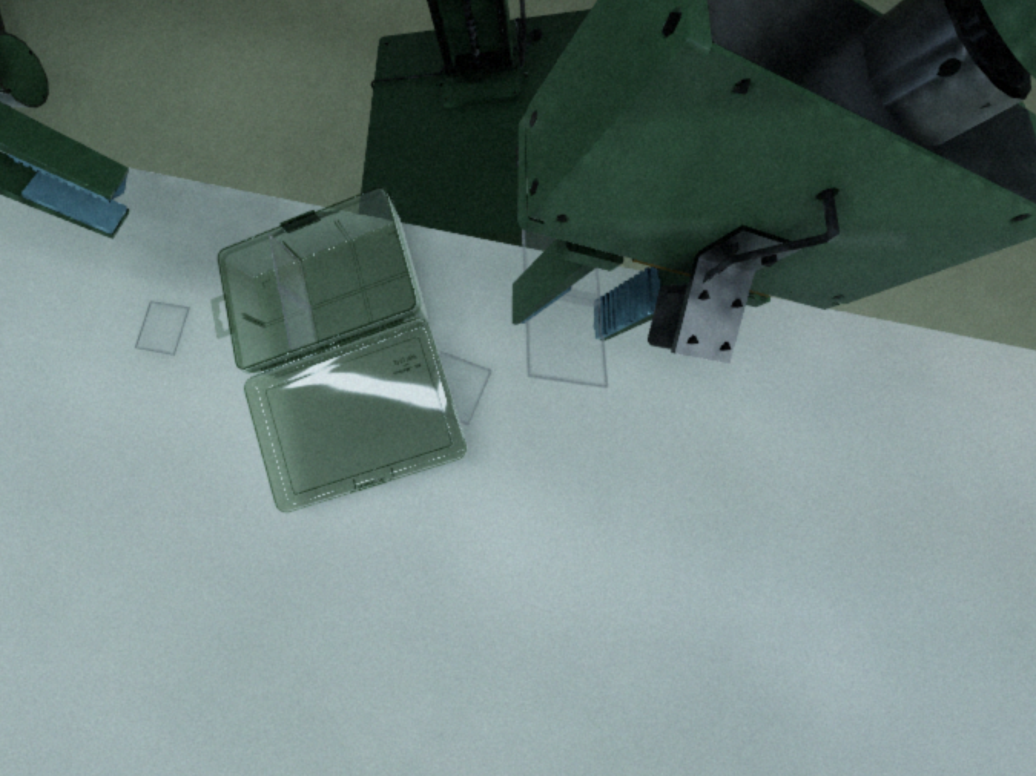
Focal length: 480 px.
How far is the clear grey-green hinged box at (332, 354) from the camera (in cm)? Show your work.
Real size ≈ 24.1 cm
Opposite edges: (289, 219), (374, 486)
Size in the image = sqrt((374 - 289)^2 + (486 - 219)^2) = 280 px
Depth = focal length * real size / size in the image = 480 * 24.1 / 280 = 41.3 cm
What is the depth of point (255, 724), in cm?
38.8
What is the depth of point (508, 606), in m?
0.365
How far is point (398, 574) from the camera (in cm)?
38.6
